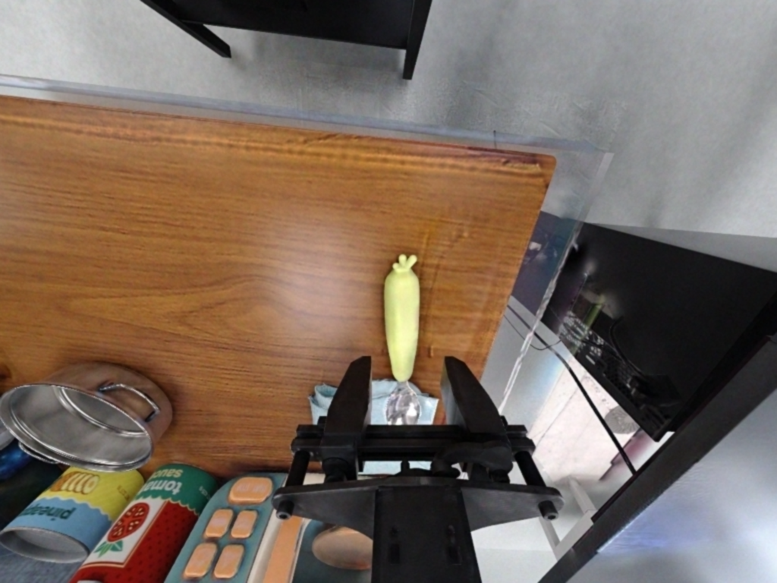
Does the silver pot at 83,426 lie left or right of the jaws?
Options: left | right
left
Does the spot at pixel 621,490 lie left or right of the jaws?
Options: right | left
right
Does the spot at pixel 209,492 lie left or right of the jaws?
Options: right | left
left
